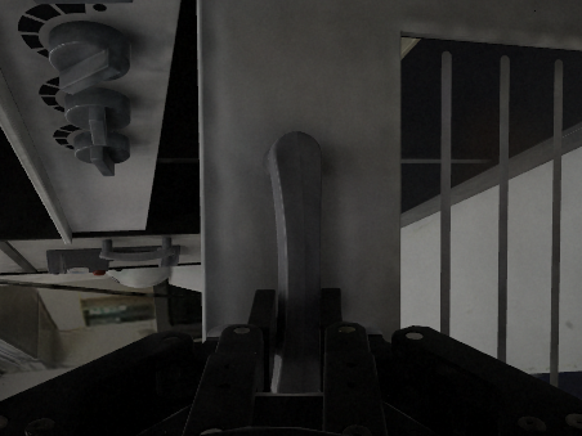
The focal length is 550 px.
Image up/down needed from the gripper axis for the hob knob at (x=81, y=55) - up
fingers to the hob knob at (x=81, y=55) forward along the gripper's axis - 9 centimetres
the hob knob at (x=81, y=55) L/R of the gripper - left
